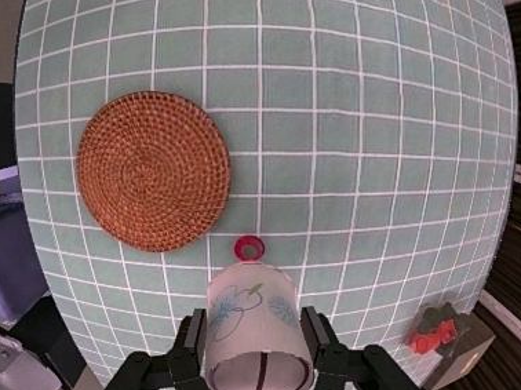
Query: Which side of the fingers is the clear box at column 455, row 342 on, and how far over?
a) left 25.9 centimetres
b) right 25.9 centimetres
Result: b) right 25.9 centimetres
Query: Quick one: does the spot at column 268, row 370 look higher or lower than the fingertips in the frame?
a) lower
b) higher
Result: a) lower
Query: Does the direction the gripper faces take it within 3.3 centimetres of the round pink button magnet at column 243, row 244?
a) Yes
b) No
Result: a) Yes
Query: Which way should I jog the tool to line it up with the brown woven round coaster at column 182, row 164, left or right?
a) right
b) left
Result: b) left
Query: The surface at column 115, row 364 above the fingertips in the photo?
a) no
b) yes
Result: a) no
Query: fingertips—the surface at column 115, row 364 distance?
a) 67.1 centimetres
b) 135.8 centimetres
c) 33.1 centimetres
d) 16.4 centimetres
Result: c) 33.1 centimetres
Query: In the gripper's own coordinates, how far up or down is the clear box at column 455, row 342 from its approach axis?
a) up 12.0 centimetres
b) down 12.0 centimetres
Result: b) down 12.0 centimetres
